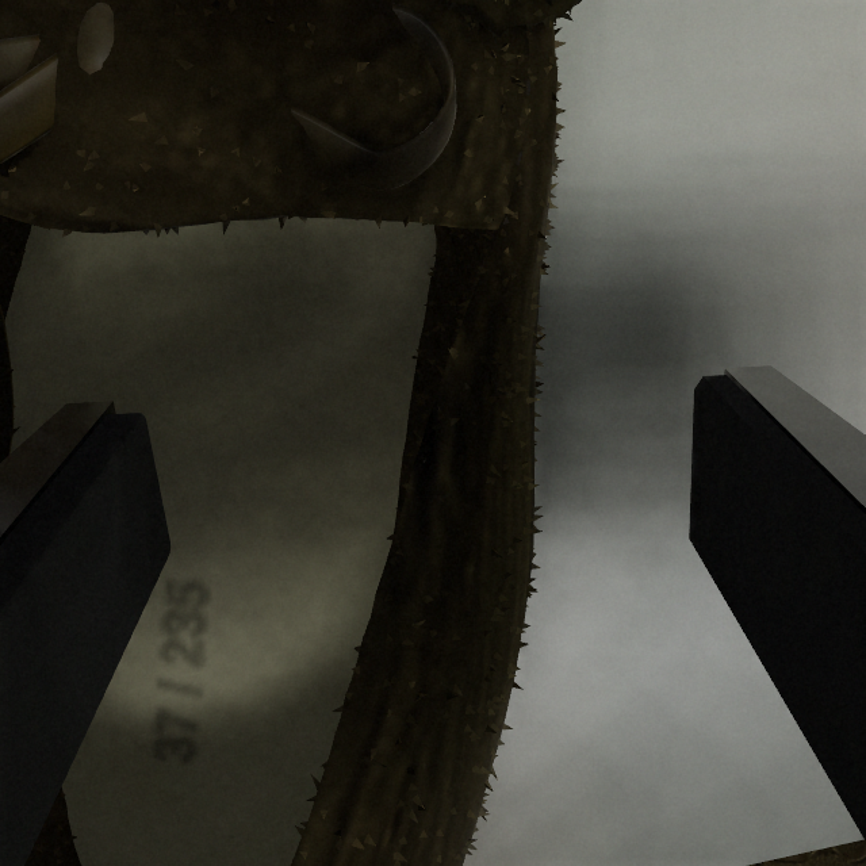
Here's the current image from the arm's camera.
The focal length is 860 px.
How far is it, along the gripper's heading, from the fingertips to pixel (597, 242), in mm? Tell me briefly.
89 millimeters in the pointing direction.
Give the lateral move that would center the gripper on pixel (441, 332). Answer in mm. Tell me briefly.
For pixel (441, 332): 4 millimeters right.
From the jaws, how far left or right is pixel (597, 242), in mm? Tell me briefly.
Probably 34 millimeters right.
Are the gripper and pixel (149, 295) aligned to within 30 millimeters?
no
Robot, how far forward along the approach axis is pixel (441, 332) from your fingertips, in mm? Tell me briefly.
Estimated 60 millimeters.
In the direction the gripper is pointing, how far off is pixel (149, 295), in mm? Tell me briefly.
Roughly 67 millimeters ahead of the tips.
